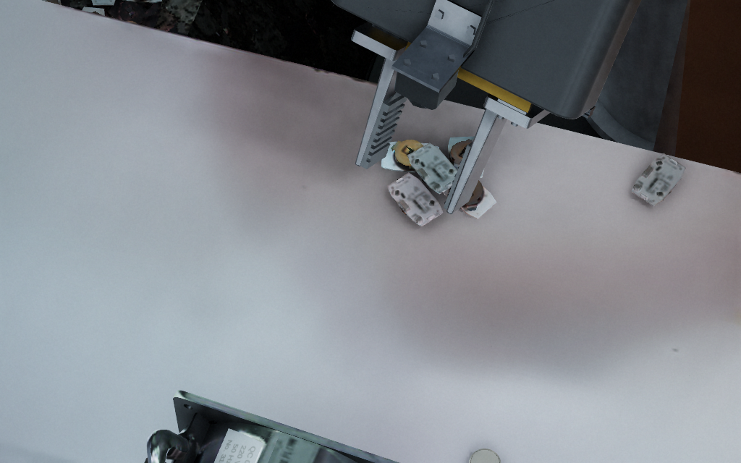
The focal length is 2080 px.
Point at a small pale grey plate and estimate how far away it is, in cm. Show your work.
Position in the image: (658, 178)
Edges: (645, 169), (671, 190)
Apparent span = √((671 − 645)² + (190 − 169)²) = 33 px
True span ≈ 1.8 cm
Distance from the camera = focal length × true span / apparent span = 2080 × 1.8 / 33 = 113.5 cm
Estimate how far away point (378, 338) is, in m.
1.072
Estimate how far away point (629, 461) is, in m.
1.038
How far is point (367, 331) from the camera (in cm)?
107.4
